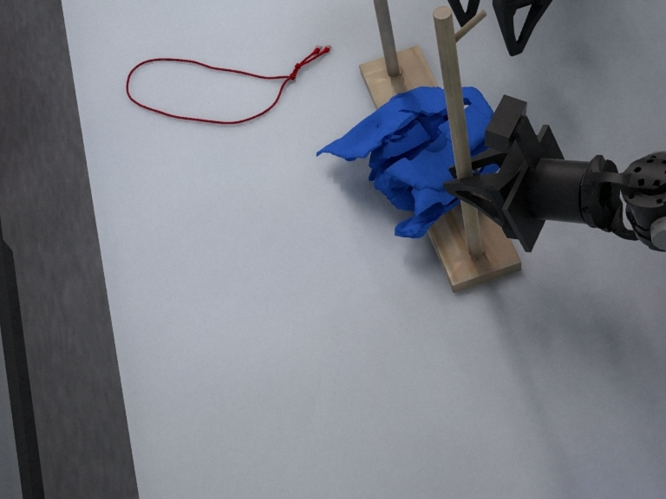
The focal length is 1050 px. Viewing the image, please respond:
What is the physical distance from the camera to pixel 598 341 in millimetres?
1084

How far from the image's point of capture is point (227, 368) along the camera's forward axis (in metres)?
1.134

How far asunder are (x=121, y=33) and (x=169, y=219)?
1.059 ft

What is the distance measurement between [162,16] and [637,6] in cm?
62.1

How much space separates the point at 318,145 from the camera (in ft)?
4.167

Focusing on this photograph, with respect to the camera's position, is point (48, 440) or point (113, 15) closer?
point (113, 15)

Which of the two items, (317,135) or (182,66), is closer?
(317,135)

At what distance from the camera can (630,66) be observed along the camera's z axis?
1.258 m

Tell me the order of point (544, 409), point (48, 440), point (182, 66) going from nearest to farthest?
point (544, 409) < point (182, 66) < point (48, 440)

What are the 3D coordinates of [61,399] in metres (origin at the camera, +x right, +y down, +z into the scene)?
(-0.513, 0.284, 1.975)

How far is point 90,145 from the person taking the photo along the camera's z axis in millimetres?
1326

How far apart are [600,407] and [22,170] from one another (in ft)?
5.201

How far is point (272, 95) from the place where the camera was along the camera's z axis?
4.334ft

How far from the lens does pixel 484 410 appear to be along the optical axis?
1065mm

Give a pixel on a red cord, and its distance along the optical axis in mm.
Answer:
(303, 61), 1329 mm

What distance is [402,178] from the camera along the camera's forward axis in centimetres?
110.2

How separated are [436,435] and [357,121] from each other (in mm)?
415

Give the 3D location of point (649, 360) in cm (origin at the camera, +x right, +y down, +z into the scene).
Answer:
(32.1, 11.3, 106.5)
